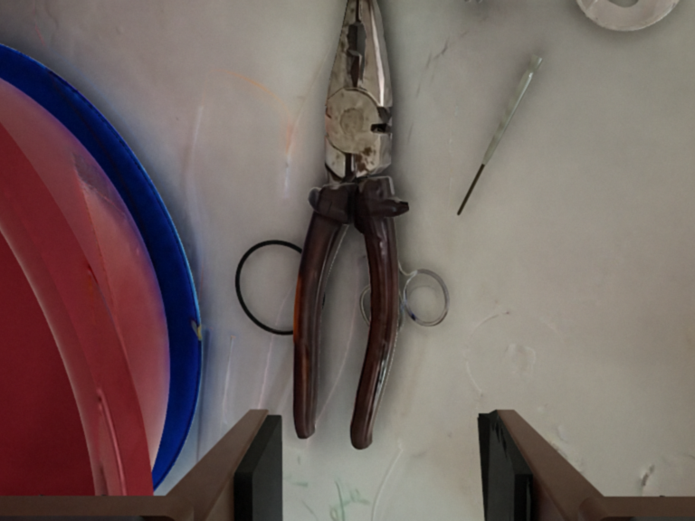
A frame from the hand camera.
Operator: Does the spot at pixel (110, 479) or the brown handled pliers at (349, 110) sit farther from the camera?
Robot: the brown handled pliers at (349, 110)
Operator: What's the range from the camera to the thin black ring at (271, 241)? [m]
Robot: 0.321 m
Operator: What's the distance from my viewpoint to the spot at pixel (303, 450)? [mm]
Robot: 347 mm
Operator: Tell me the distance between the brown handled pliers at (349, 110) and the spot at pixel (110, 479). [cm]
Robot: 16.1 cm
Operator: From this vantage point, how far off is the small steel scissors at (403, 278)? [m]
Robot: 0.302 m
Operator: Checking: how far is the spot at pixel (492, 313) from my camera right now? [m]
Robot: 0.295 m
